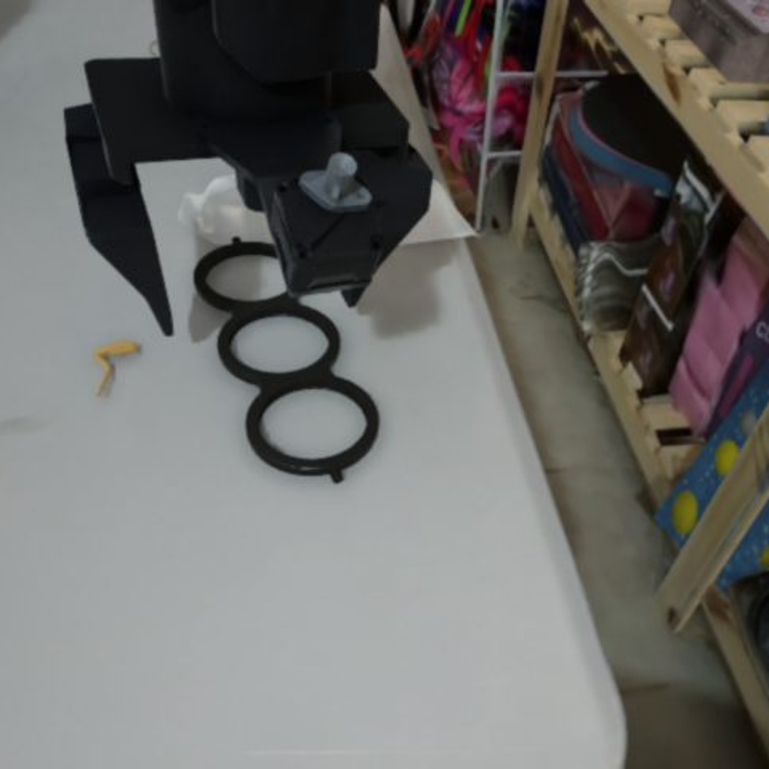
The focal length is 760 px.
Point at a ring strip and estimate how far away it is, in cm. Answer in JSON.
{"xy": [239, 319], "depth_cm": 35.9}
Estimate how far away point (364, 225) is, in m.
0.213
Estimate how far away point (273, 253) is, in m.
0.404
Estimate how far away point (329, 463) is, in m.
0.308
